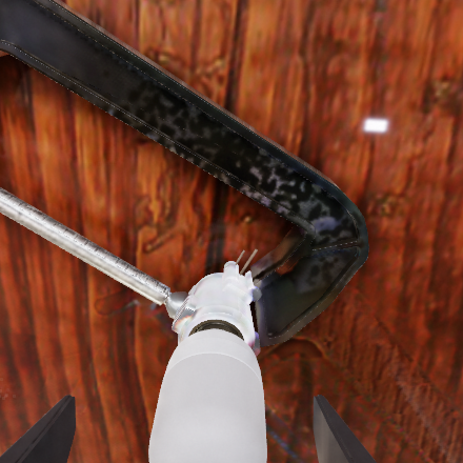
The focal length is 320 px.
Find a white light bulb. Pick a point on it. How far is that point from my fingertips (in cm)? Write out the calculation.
Where the fingertips would meet: at (194, 412), depth ≈ 9.8 cm
White light bulb: at (216, 365), depth ≈ 13.3 cm
Ahead = object depth - fingertip depth = 13.3 - 9.8 = 3.5 cm
Right of the fingertips ≈ 0.6 cm
Down from the fingertips ≈ 0.2 cm
Straight-line distance = √(ahead² + right² + down²) = √(3.5² + 0.6² + 0.2²) = 3.6 cm
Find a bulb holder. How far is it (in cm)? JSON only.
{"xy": [206, 301], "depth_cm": 18.4}
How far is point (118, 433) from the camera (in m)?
0.274
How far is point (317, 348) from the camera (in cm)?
24.6
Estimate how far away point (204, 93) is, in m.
0.200
